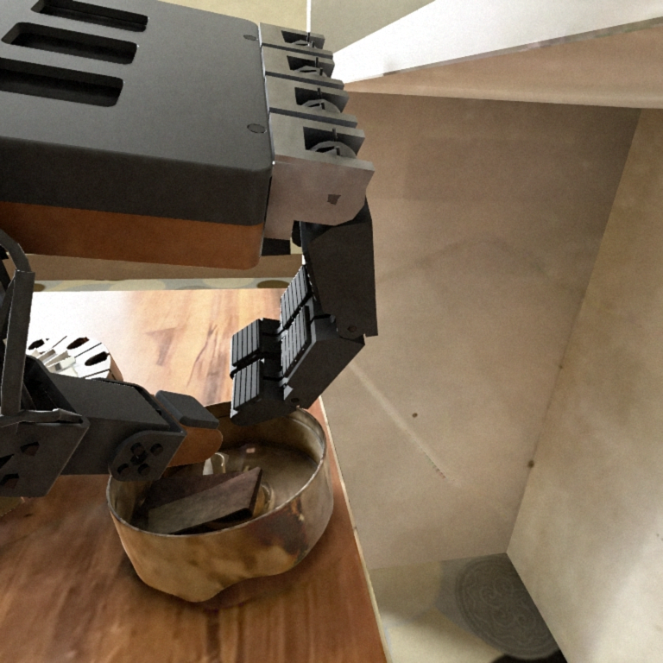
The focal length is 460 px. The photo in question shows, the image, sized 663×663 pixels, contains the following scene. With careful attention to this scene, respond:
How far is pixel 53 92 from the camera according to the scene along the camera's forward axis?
13.4 centimetres

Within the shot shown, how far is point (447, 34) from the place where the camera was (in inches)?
5.17

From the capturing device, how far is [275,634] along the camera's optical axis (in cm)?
17.6

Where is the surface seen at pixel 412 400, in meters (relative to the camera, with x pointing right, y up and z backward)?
(0.102, -0.087, -0.583)

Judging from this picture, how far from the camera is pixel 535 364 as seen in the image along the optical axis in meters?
0.591

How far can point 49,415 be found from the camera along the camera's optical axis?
11.6cm

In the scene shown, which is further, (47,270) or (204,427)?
(47,270)

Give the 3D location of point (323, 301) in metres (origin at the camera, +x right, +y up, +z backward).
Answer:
(-0.003, 0.011, -0.163)

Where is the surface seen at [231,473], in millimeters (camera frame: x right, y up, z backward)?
(-48, -68, -221)

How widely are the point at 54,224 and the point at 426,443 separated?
56.6 centimetres

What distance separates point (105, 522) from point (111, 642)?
0.060 m

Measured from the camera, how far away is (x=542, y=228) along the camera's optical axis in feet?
1.669

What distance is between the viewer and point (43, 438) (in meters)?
0.121

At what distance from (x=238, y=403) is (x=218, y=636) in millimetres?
90

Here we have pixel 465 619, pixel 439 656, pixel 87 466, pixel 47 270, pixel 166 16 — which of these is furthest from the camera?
pixel 47 270

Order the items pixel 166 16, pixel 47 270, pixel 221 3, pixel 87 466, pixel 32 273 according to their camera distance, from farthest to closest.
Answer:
1. pixel 47 270
2. pixel 221 3
3. pixel 166 16
4. pixel 87 466
5. pixel 32 273

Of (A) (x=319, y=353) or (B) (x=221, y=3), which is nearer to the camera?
(A) (x=319, y=353)

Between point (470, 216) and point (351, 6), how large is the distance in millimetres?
223

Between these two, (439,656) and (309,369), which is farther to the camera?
(439,656)

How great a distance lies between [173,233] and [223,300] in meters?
0.352

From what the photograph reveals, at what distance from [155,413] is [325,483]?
76mm

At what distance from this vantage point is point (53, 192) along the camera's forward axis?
0.371 feet

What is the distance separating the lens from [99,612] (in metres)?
0.181
